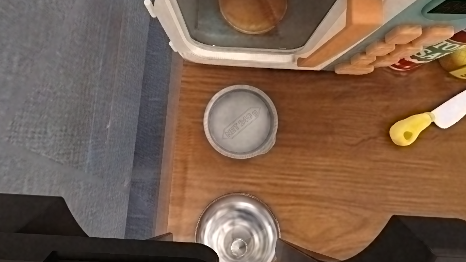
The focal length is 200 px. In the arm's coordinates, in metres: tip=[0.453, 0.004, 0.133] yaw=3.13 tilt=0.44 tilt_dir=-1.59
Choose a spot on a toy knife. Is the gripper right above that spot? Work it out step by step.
Toy knife: at (400, 129)
Where the gripper would land: (225, 207)
Error right in the picture: about 0.186 m
Error up in the picture: about 0.094 m
Picture right, in the arm's axes = (cos(yaw), sin(yaw)) = (cos(3.13), sin(3.13)) = (-1.000, 0.012)
Picture up, in the arm's axes = (-sin(yaw), cos(yaw)) = (-0.012, -1.000)
Move = error right * picture right + error up * picture up = 0.186 * (-1.000, 0.012) + 0.094 * (-0.012, -1.000) = (-0.187, -0.092) m
Goal = tip + move = (0.453, 0.004) + (-0.187, -0.092) = (0.266, -0.088) m
Length of the move = sqrt((-0.187)^2 + (-0.092)^2) = 0.208 m
Lined up (within 0.02 m)? 0.208 >= 0.02, so no
